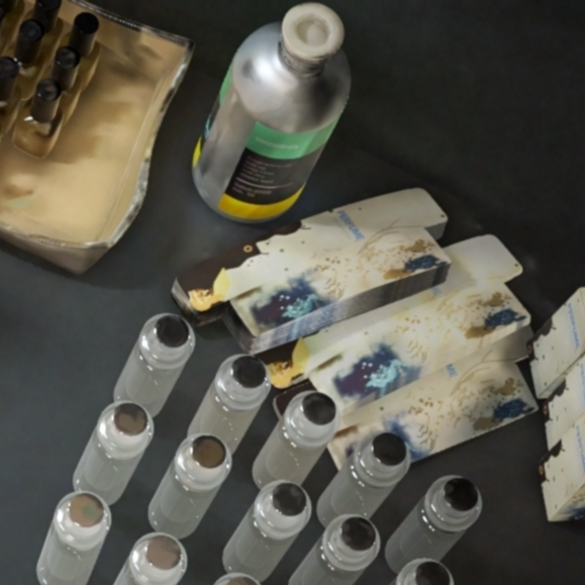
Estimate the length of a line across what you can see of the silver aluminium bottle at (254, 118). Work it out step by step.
Real size ≈ 6.9 cm
Edges: (215, 101), (322, 149)
Size in pixels = √((322 - 215)² + (149 - 101)²) = 117 px
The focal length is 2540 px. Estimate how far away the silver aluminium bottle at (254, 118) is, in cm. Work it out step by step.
Distance from the camera = focal length × real size / size in pixels = 2540 × 6.9 / 117 = 149.8 cm
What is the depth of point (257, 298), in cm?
152.4
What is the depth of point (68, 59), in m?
1.527
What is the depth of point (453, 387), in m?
1.546
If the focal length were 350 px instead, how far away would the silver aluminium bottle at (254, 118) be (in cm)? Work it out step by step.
Distance from the camera = focal length × real size / size in pixels = 350 × 6.9 / 117 = 20.6 cm
